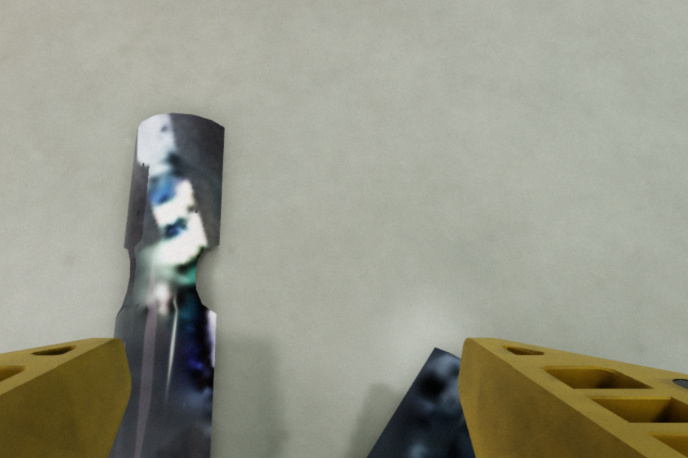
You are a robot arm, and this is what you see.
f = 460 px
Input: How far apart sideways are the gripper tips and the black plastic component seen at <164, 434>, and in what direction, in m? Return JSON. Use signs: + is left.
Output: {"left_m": 0.039}
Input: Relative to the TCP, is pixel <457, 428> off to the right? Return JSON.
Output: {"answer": true}
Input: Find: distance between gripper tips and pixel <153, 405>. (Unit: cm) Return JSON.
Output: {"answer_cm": 6.1}
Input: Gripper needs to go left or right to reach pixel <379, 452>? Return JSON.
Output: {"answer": "right"}
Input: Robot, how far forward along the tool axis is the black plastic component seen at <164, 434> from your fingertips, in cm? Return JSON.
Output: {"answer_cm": 2.0}
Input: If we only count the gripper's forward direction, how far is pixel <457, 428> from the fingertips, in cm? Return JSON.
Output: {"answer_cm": 2.1}
